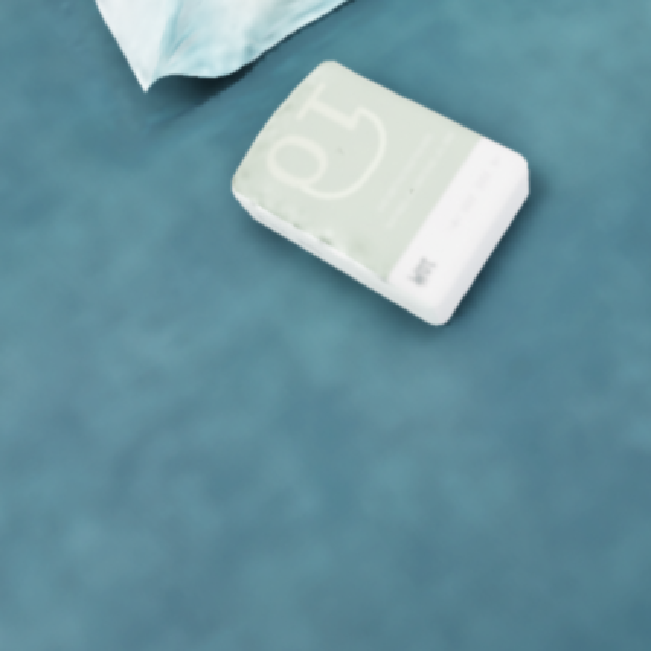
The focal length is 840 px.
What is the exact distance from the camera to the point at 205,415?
252 millimetres

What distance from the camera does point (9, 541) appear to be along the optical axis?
10.09 inches

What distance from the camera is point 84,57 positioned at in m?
0.296

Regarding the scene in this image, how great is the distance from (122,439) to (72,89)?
12.3 centimetres

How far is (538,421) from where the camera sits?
228 mm

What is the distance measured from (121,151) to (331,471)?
0.127m

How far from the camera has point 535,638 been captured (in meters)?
0.216

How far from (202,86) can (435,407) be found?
0.134m

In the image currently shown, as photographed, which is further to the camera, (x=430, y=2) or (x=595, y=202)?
(x=430, y=2)

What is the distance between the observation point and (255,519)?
0.790 ft

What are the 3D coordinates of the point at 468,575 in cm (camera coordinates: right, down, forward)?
(3.8, 6.5, 22.3)

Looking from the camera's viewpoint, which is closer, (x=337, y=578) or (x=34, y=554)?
(x=337, y=578)

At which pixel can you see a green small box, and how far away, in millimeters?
(340, 166), 235 millimeters

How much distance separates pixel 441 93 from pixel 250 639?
16.8 cm

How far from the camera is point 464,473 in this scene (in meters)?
0.230

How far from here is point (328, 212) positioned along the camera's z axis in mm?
232

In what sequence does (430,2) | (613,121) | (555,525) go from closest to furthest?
(555,525), (613,121), (430,2)

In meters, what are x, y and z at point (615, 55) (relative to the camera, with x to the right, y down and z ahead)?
(0.091, -0.085, 0.250)
